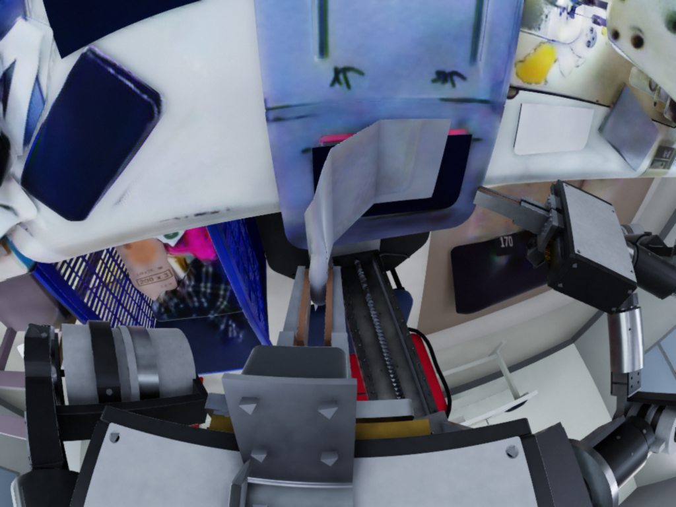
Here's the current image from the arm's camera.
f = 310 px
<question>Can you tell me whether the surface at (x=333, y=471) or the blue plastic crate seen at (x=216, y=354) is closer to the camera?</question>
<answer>It looks like the surface at (x=333, y=471) is nearer.</answer>
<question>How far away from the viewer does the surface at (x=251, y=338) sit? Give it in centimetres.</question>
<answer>The surface at (x=251, y=338) sits about 83.3 centimetres away.</answer>
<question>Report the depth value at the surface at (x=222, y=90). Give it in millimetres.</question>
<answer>It's about 182 millimetres away.</answer>
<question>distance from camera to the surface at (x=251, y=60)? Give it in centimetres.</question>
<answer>It's 17.2 centimetres away.</answer>
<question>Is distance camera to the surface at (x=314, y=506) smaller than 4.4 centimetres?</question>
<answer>no</answer>
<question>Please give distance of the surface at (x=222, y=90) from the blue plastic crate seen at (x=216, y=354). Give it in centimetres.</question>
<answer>79.1 centimetres or so.</answer>
